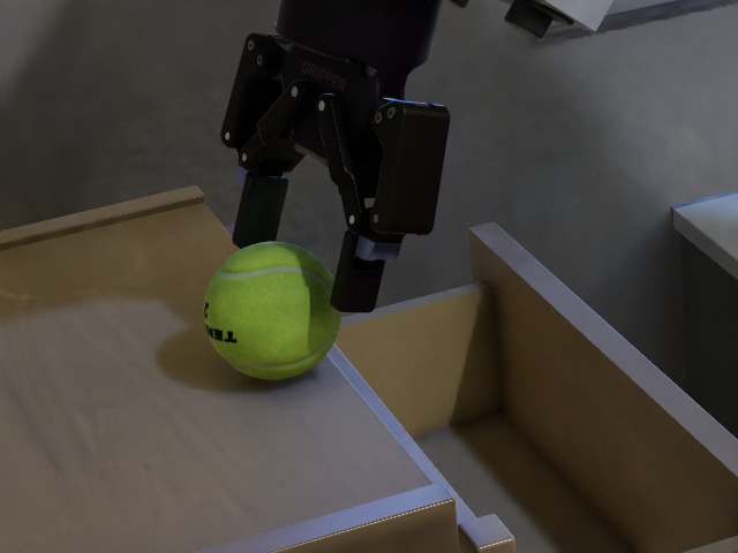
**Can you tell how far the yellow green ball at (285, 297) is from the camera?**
1.01 meters.

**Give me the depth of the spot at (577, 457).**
1.25 meters.

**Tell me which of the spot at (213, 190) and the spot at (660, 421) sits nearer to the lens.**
The spot at (660, 421).

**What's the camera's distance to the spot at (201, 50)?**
1.32 meters.

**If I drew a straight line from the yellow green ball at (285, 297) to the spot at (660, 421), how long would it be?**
0.23 meters.

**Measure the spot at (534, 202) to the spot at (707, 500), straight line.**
0.39 meters.

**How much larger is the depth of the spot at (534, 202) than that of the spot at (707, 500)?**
0.35 meters.

